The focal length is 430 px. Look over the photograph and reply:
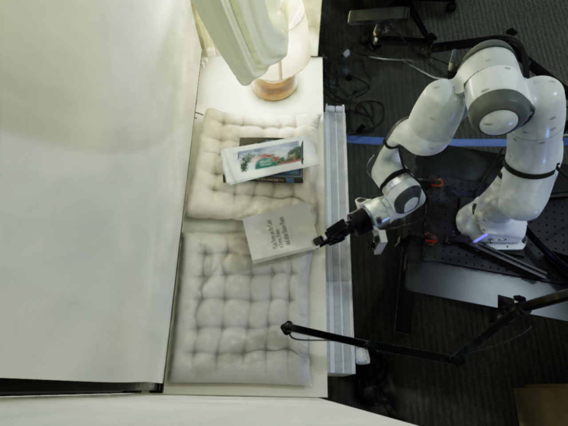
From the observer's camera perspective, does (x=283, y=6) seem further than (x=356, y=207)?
No

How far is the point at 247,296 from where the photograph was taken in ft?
4.21

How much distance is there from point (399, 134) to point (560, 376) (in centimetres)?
159.5

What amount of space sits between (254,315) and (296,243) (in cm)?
24.3

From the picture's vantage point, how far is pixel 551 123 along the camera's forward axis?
2.877 ft

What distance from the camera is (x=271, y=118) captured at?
1505mm

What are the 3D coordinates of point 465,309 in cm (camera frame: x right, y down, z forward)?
(86.7, 46.1, 204.6)

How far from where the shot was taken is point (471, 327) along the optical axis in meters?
2.01

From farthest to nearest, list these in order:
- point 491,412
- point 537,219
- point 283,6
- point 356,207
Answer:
point 356,207 → point 491,412 → point 537,219 → point 283,6

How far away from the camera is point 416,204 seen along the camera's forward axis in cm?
121.0

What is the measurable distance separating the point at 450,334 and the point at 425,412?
0.36m

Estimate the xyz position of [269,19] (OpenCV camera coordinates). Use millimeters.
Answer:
(-25, -329, 730)

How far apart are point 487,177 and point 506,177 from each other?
44.4cm

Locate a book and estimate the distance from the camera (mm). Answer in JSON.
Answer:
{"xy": [270, 233], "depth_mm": 1270}

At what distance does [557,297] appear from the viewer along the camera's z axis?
1030 millimetres

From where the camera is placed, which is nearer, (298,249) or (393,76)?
(298,249)

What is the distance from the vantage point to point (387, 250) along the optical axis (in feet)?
7.09

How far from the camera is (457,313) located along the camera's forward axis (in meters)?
2.04
